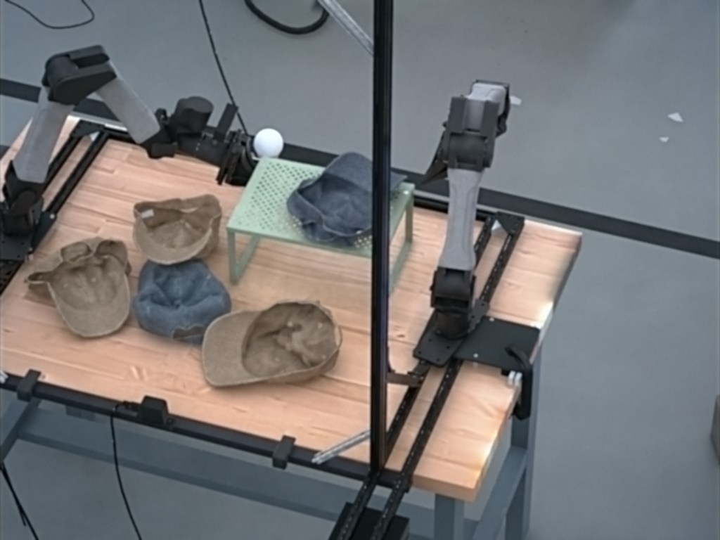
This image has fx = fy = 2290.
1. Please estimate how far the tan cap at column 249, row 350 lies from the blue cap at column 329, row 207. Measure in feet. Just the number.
1.0
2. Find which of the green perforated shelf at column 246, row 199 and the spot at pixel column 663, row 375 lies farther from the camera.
spot at pixel column 663, row 375
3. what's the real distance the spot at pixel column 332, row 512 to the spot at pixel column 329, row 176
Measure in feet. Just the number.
2.5
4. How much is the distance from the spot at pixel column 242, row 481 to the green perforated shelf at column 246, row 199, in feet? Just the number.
2.3
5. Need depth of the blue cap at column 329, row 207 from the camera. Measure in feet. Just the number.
14.7
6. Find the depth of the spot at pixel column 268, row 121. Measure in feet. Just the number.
20.8
